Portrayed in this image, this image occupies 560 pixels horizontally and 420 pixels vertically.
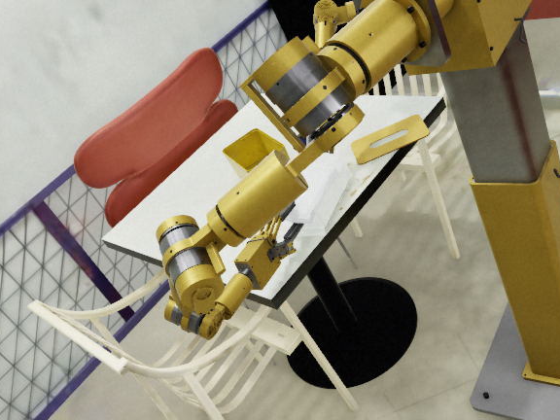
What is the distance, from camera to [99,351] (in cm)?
149.9

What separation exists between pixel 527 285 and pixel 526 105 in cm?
49.9

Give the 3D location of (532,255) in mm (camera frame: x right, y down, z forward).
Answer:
(591, 106, 1497)

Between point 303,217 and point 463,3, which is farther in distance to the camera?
point 303,217

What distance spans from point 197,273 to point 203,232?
69 mm

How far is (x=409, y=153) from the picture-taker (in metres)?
2.270

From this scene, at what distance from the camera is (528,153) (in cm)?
132.4

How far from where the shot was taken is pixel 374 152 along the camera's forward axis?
5.680ft

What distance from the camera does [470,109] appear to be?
51.72 inches

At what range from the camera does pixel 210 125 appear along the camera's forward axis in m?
2.311

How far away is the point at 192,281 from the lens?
39.52 inches

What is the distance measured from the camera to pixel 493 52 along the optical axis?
1.118 meters

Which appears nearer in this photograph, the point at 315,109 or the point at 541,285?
the point at 315,109

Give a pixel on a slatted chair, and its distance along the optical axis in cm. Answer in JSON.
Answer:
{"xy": [418, 164], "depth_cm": 219.3}

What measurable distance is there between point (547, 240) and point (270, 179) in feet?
2.554

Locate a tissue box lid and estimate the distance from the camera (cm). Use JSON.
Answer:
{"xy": [418, 131], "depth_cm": 171.7}

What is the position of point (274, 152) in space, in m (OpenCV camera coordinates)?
(-0.008, -0.090, 1.004)

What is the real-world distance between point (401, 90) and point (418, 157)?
391mm
